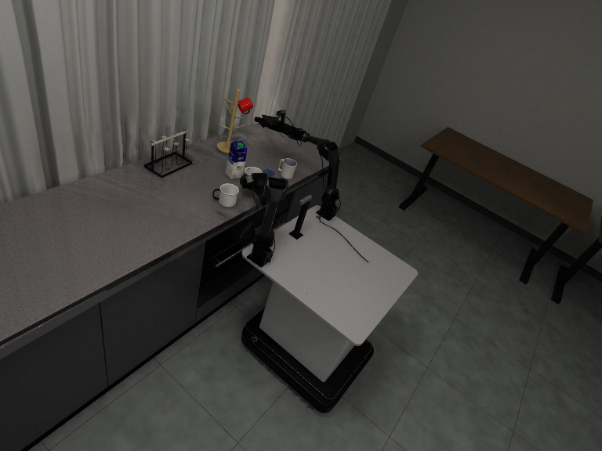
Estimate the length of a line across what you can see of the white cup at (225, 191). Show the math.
Physical size: about 11.8 cm
Opposite edges: (222, 205), (228, 183)
Apparent size = sqrt((228 - 222)^2 + (205 - 183)^2) = 23 px
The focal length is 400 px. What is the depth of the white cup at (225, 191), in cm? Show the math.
Distance from the camera = focal length * physical size / apparent size = 400 * 11.8 / 23 = 205.2 cm
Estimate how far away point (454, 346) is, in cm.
284.8
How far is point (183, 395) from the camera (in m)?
2.107
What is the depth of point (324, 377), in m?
2.149
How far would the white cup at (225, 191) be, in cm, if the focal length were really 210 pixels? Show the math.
Distance from the camera = focal length * physical size / apparent size = 210 * 11.8 / 23 = 107.7 cm
